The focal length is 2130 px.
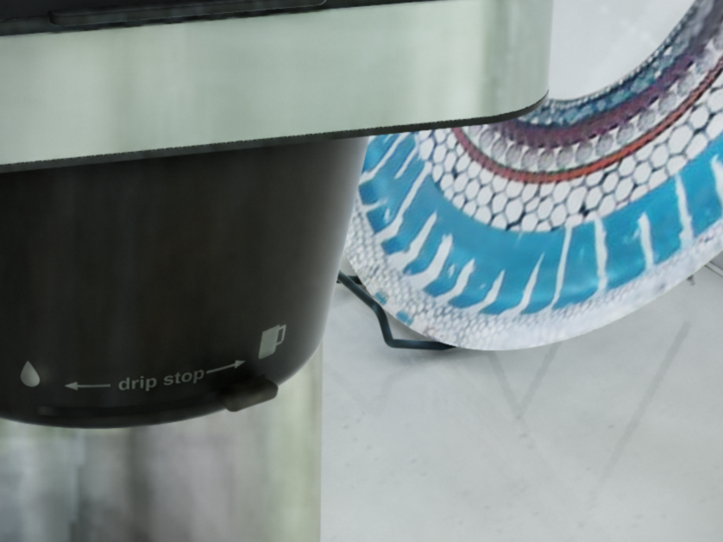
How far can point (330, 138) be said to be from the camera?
440 mm

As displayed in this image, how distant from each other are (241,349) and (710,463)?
19.72 inches

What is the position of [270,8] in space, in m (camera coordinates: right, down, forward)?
(-0.018, -0.052, 0.421)

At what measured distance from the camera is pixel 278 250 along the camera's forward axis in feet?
1.576

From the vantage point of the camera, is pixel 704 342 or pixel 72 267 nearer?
pixel 72 267

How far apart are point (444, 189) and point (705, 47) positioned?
0.586 feet

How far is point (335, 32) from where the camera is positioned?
0.431 meters

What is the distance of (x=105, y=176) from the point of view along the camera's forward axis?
0.449 m

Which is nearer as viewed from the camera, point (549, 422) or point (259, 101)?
point (259, 101)

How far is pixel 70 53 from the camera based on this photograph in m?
0.416

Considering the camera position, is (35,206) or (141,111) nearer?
(141,111)

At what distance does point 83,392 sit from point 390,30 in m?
0.114

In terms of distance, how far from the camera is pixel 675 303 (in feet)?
3.640

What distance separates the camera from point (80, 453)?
643 millimetres

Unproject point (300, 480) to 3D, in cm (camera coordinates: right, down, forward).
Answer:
(-1.9, 6.6, 67.2)

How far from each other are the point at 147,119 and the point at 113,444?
0.237m

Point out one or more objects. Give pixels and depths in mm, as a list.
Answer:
- wire plate stand (368, 300): 1032 mm

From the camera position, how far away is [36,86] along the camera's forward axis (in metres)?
0.416
